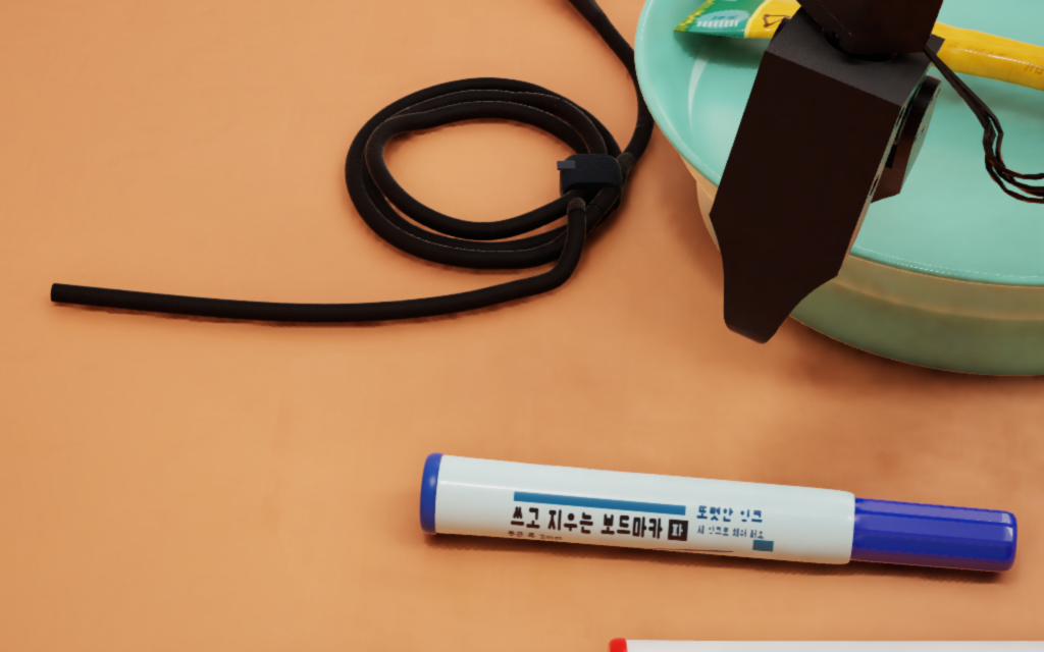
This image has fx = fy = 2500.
how big is the blue-capped white marker at (825, 518) lengthwise
Measure in centimetres. Leave out the unit.
9.7
What's nearer the camera in this picture, the blue-capped white marker at (825, 518) or the coiled black cable at (474, 99)?
blue-capped white marker
Before I do anything, I need to know how wide the blue-capped white marker at (825, 518) is. Measure in centimetres. Leave out the unit.
1.7
What's the as-the-crow-flies distance from the blue-capped white marker at (825, 518) to the coiled black cable at (474, 99) (centimetres)? Leave out the unit.
19.7
